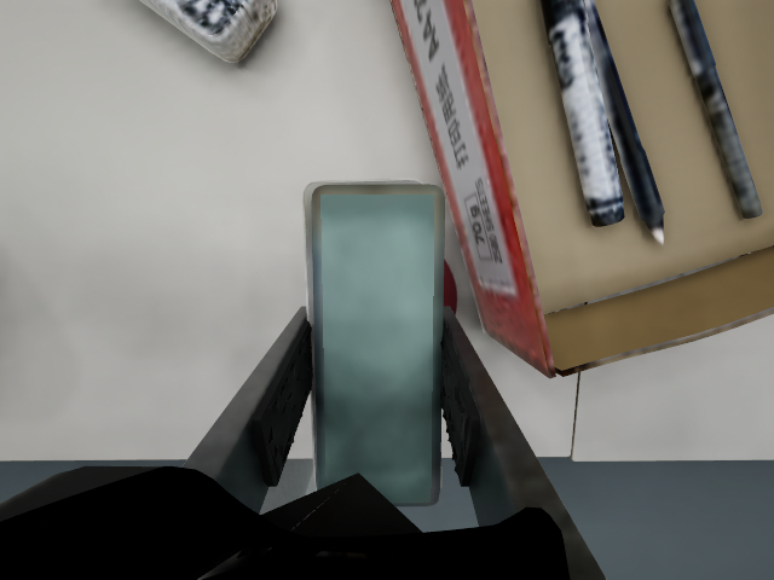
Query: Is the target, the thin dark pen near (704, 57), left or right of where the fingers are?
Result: right
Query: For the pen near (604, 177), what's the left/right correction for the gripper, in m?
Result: 0.124 to the right
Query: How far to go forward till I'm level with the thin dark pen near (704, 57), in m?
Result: 0.099
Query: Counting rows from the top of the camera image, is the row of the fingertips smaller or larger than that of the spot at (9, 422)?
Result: smaller
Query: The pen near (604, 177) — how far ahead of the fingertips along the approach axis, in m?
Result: 0.074
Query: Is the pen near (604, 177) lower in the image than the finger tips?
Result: no
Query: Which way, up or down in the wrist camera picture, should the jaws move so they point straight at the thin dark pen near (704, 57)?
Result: up
